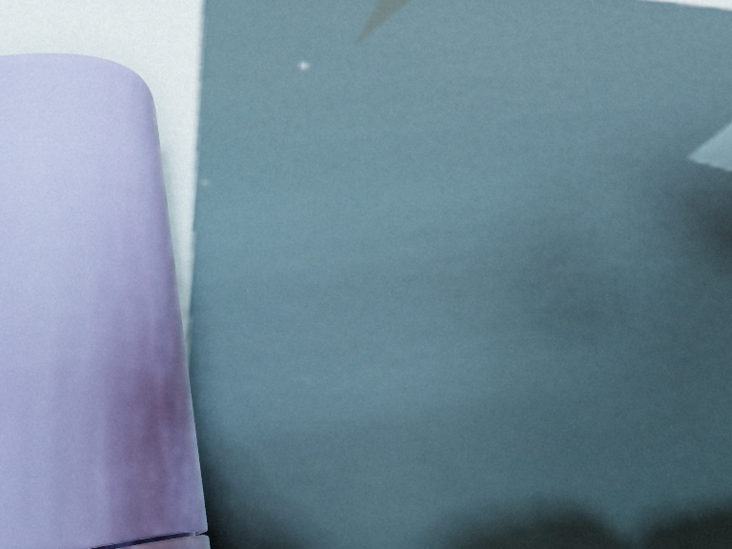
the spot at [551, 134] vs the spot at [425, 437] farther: the spot at [551, 134]
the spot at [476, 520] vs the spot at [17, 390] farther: the spot at [476, 520]
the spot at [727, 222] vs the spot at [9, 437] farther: the spot at [727, 222]
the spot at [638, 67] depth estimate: 0.130 m
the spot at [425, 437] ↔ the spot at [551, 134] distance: 0.056 m
